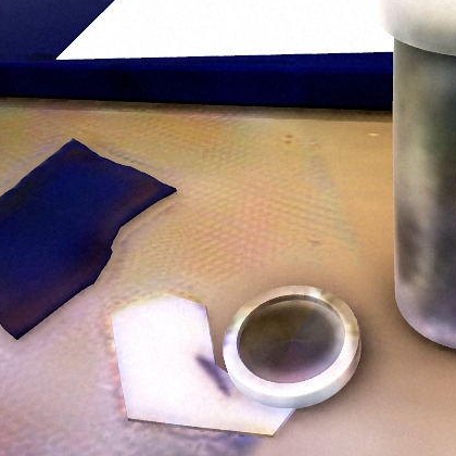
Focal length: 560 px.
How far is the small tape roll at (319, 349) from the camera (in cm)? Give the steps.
Actual size ≈ 5.2 cm
Edge pixels: (222, 346), (360, 346)
Apparent size = 360 − 222 = 138 px
Depth = focal length × actual size ÷ apparent size = 560 × 5.2 ÷ 138 = 21.1 cm
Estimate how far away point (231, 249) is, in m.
0.269
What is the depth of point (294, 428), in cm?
19.2
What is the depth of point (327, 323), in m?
0.219
